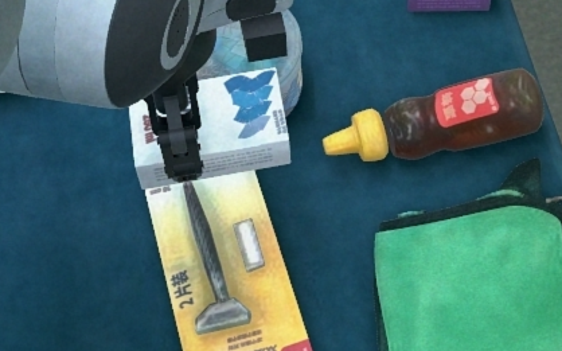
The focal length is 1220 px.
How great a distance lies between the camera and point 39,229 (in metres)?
1.001

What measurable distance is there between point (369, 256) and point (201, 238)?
0.135 metres

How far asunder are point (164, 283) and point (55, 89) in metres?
0.382

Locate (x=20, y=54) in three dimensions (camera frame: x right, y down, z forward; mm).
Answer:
(-128, -60, 597)

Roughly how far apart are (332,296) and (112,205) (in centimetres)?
20.1

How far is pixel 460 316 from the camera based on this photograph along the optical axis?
3.012 ft

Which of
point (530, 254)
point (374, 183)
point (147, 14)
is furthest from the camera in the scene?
point (374, 183)

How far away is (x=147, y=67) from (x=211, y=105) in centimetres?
28.7

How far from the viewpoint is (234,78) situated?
0.904 meters

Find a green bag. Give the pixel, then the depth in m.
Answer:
(537, 287), 0.924 m

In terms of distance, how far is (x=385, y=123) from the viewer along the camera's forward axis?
997mm

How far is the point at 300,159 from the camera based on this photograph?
101.5cm

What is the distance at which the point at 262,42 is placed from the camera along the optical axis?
74.6 cm

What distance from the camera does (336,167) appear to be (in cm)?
100.9

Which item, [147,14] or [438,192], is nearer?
[147,14]

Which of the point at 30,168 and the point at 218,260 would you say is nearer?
the point at 218,260

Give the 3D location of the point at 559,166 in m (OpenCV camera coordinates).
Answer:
(0.228, -0.008, 0.995)

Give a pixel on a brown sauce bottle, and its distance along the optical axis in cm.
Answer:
(476,100), 96.7 cm

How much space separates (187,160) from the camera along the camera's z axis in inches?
31.94
